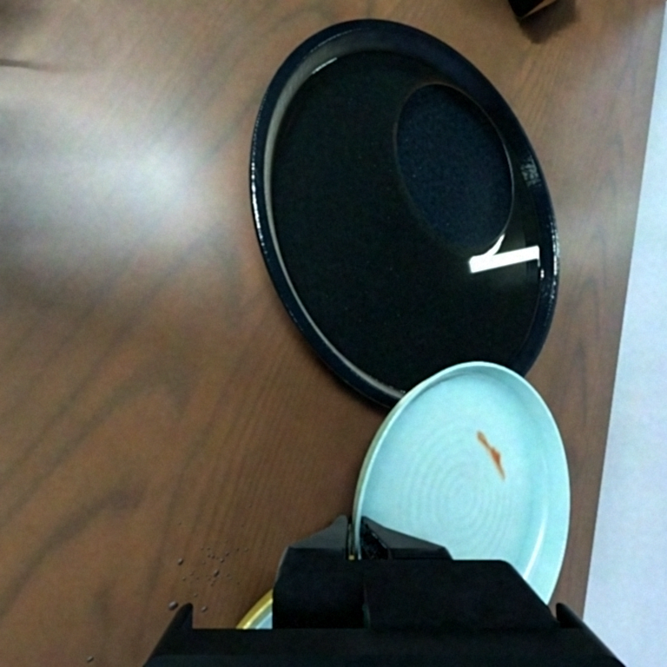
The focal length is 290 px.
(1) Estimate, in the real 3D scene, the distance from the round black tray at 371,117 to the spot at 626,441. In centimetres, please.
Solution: 52.0cm
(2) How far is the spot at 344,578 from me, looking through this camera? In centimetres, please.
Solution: 7.9cm
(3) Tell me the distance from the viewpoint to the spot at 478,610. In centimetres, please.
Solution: 6.7cm
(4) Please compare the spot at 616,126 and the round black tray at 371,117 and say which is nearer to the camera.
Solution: The round black tray at 371,117
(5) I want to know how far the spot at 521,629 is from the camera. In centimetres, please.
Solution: 6.4cm
